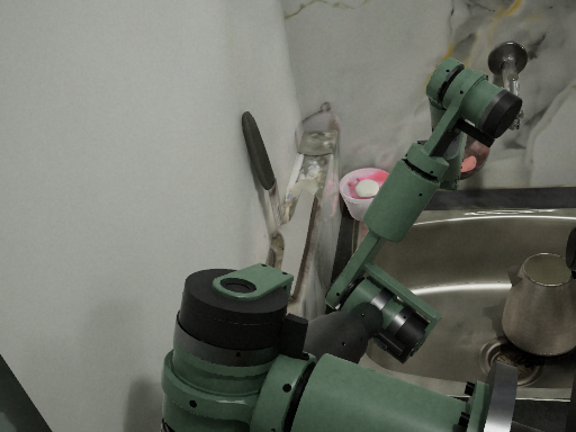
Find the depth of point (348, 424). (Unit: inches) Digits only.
18.2
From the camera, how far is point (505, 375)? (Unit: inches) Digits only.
17.8
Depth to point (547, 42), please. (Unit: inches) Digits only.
46.8
